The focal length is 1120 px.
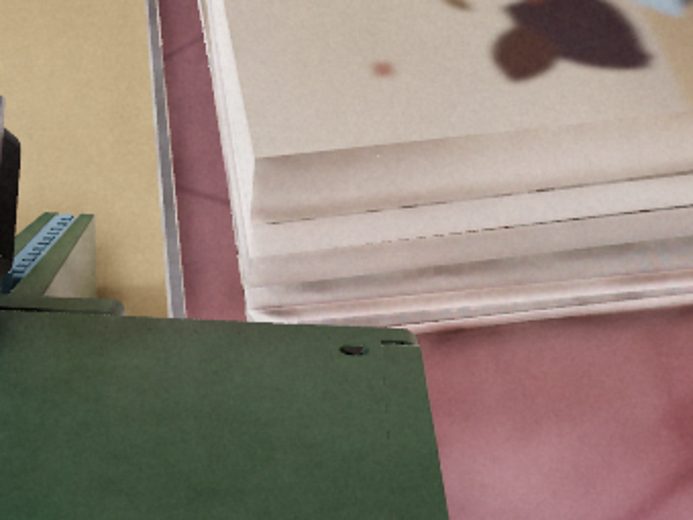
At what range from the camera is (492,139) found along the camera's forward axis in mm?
230

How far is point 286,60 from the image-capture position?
9.38 inches

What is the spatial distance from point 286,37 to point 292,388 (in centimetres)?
11.3

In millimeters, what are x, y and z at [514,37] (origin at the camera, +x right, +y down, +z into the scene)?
(36, -48, 244)

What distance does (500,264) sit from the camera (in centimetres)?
28.3

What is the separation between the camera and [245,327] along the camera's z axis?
0.171 metres

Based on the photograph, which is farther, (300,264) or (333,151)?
(300,264)

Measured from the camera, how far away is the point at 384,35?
243 millimetres

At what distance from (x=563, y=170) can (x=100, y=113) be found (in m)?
0.129

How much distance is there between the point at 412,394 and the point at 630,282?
0.498 ft

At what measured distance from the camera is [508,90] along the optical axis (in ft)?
0.770

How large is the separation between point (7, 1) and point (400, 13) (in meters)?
0.136

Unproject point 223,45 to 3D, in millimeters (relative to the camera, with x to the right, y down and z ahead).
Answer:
(-29, -49, 261)

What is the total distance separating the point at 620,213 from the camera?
0.268 m

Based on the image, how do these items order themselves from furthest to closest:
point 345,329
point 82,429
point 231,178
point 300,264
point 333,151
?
point 231,178 > point 300,264 > point 333,151 > point 345,329 > point 82,429

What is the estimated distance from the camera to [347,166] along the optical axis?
230mm

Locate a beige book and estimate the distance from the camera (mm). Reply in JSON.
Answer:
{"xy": [647, 194], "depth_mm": 260}

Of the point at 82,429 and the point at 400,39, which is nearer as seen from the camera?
the point at 82,429
